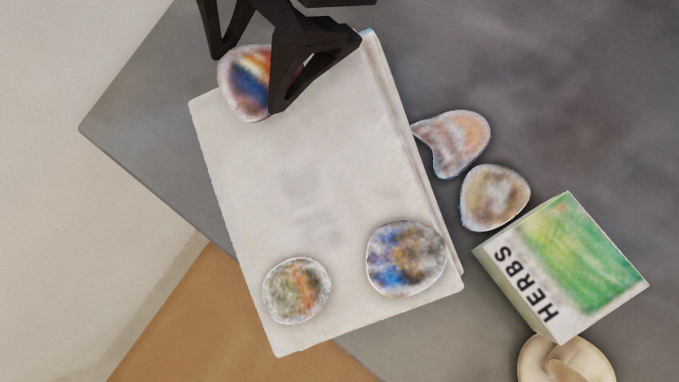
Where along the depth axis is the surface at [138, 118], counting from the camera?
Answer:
Approximately 482 mm.
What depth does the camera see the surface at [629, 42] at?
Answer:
Looks like 407 mm.
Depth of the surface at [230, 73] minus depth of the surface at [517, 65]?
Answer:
About -83 mm.
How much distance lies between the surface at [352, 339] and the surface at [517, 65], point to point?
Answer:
~299 mm
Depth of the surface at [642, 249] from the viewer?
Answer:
Around 378 mm.
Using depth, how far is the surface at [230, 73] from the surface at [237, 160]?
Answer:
Roughly 70 mm in a straight line.
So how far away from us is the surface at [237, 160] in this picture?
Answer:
Approximately 368 mm.
